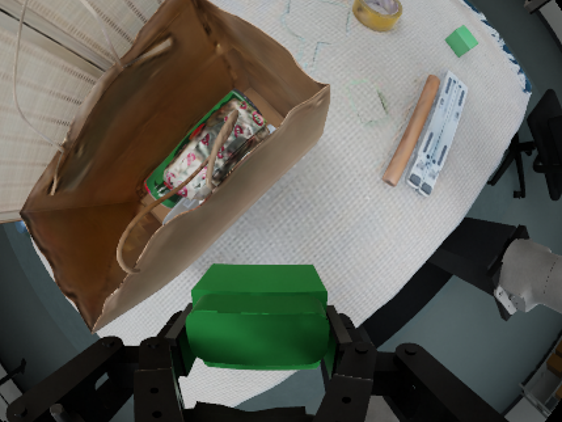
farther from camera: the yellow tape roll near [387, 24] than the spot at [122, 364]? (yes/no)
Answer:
Yes.
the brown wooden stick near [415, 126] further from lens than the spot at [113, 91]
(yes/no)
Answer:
Yes.
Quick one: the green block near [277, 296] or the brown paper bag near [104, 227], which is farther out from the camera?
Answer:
The brown paper bag.
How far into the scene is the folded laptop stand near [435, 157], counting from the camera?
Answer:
Approx. 37.0 cm.
